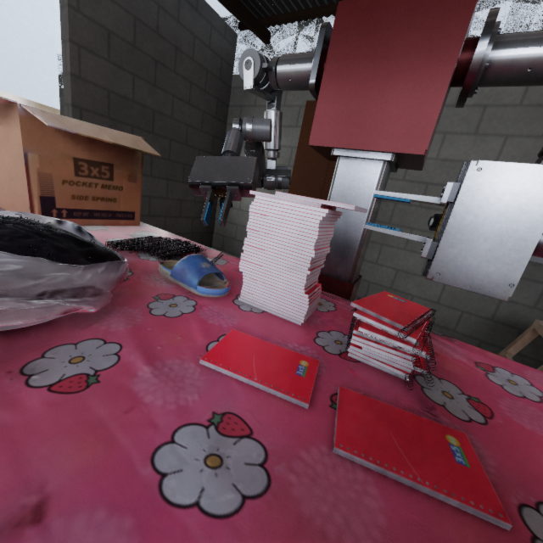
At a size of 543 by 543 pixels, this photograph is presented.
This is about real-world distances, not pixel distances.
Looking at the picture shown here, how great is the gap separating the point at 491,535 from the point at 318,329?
268 millimetres

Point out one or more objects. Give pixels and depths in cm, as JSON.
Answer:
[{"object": "plastic bag", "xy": [36, 299], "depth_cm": 25.5}, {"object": "red notebook", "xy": [360, 438], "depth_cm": 22.2}]

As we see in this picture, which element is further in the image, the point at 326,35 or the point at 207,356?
the point at 326,35

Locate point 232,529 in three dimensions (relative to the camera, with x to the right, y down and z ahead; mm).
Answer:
(-24, 158, 150)

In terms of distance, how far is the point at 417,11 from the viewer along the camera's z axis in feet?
1.550

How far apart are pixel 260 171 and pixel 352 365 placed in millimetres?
660

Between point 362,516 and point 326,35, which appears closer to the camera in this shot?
point 362,516

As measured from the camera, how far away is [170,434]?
0.650 ft

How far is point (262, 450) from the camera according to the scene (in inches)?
7.87

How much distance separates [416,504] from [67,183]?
0.965 metres

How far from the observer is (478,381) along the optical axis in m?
0.357

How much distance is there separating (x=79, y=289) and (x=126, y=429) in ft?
0.610

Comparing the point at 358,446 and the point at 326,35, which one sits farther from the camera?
the point at 326,35

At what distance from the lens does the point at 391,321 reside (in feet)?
1.064

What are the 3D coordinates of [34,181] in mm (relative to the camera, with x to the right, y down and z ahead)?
(-625, -238, 648)

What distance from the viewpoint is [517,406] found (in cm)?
31.8

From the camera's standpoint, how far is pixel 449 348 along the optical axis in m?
0.441

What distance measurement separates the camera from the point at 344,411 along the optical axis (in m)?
0.248
